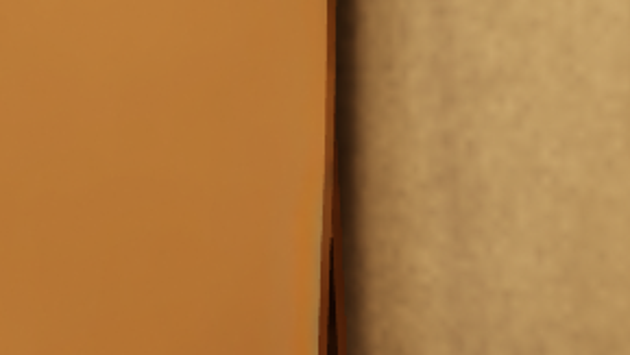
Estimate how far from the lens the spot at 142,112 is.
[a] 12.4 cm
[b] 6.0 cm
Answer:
a
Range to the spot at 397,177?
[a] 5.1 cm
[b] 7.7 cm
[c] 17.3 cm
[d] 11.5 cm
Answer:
d
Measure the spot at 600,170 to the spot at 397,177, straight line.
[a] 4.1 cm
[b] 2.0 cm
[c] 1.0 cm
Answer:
b
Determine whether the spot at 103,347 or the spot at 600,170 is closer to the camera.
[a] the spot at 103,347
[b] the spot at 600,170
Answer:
b
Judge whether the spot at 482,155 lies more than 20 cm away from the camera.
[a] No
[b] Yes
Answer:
a
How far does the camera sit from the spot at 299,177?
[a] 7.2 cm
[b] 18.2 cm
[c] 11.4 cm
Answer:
c
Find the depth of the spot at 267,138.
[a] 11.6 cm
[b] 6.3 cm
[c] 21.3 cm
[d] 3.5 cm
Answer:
a
